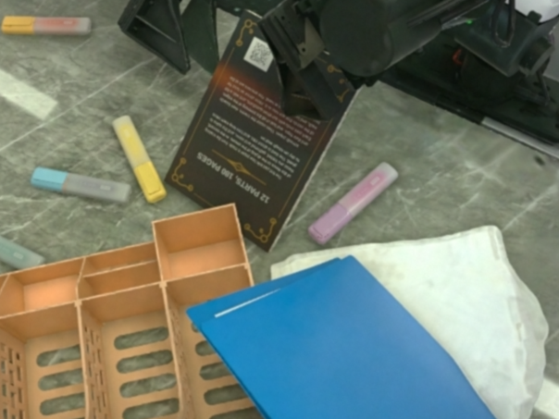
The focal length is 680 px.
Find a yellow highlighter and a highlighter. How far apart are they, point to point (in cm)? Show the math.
Yellow highlighter: at (128, 132), depth ≈ 79.3 cm
Highlighter: at (82, 185), depth ≈ 76.8 cm
Gap across the image ≈ 7.8 cm
Depth gap = 79.3 − 76.8 = 2.5 cm
Distance = √(gap across the image² + depth gap²) = √(7.8² + 2.5²) = 8.2 cm
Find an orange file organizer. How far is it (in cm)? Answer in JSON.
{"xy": [179, 254], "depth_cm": 72.9}
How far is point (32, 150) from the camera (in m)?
0.81
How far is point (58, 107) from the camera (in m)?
0.84
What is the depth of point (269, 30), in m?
0.53
